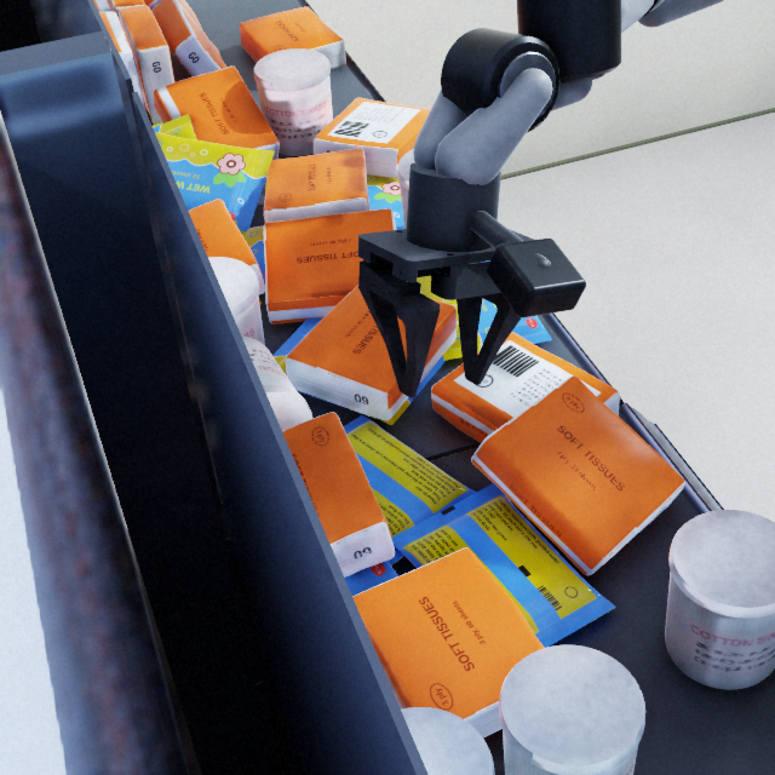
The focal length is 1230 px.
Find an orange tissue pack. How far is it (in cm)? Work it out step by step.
Location: (586, 516)
Endpoints: (520, 413), (639, 532)
Apparent size = √((639 − 520)² + (532 − 413)²) = 168 px
Real size ≈ 10.9 cm
Depth = focal length × real size / apparent size = 1230 × 10.9 / 168 = 79.8 cm
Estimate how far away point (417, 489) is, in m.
0.850
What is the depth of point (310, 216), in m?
1.057
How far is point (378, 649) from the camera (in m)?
0.714
